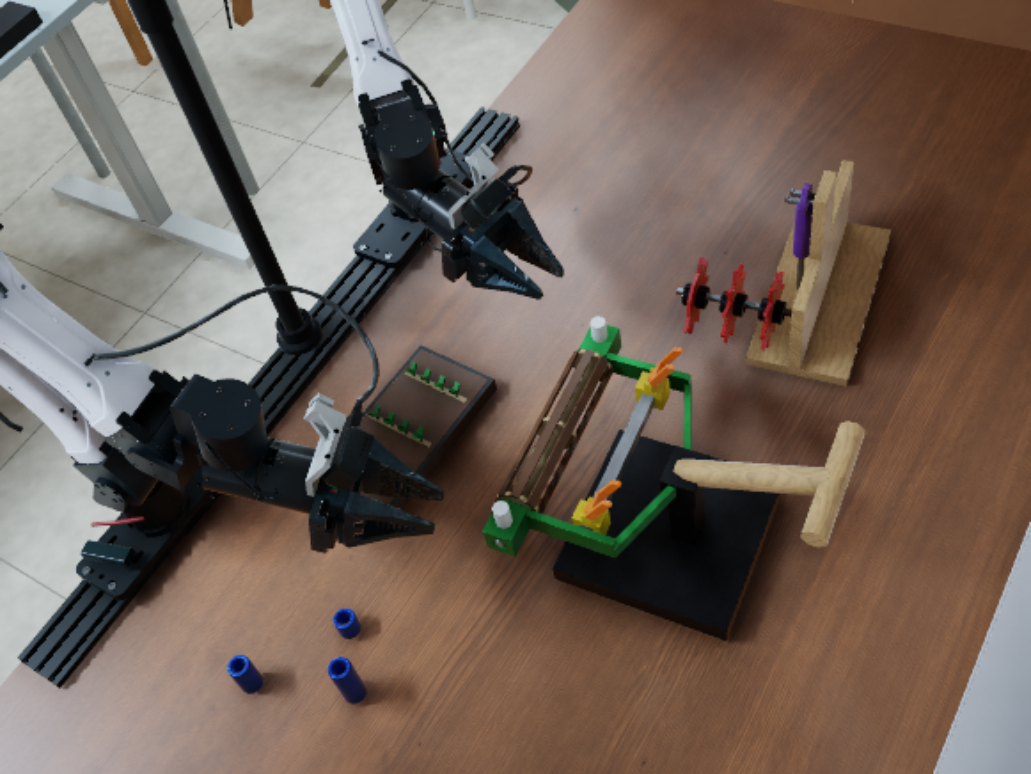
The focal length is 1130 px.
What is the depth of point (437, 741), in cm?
101.3
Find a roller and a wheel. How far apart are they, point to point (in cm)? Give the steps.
Roller: at (550, 453), depth ≈ 101.4 cm
Wheel: at (694, 300), depth ≈ 117.9 cm
Offset in the image plane ≈ 21.7 cm
Depth offset = 117.9 − 101.4 = 16.5 cm
Total distance = √(offset in the image plane² + depth offset²) = √(21.7² + 16.5²) = 27.3 cm
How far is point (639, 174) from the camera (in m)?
1.420
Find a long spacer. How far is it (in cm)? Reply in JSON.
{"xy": [339, 668], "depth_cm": 102.4}
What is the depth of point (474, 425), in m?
1.224
